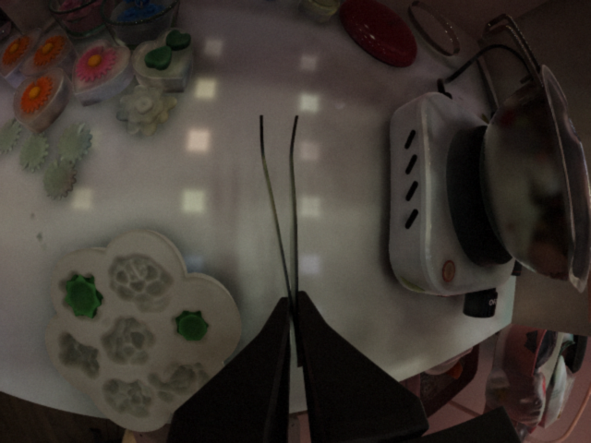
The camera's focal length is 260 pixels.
Input: Say which is nearer to the lens: the steel wax pot at (537, 157) or the pale green wax flower at (77, 144).
(a) the steel wax pot (b) the pale green wax flower
Output: (a) the steel wax pot
Input: Say which is nearer to the lens: point (532, 164) or the white silicone succulent mold at (142, 274).
(a) point (532, 164) (b) the white silicone succulent mold at (142, 274)
Output: (a) point (532, 164)
Input: Say which is nearer to the lens: the green wax succulent at (186, 327) or the red round lid at (373, 30).
(a) the red round lid (b) the green wax succulent
Output: (b) the green wax succulent
Input: Say which is nearer to the lens: point (195, 214) or the metal tweezers at (285, 281).
(a) point (195, 214) (b) the metal tweezers at (285, 281)
Output: (b) the metal tweezers at (285, 281)
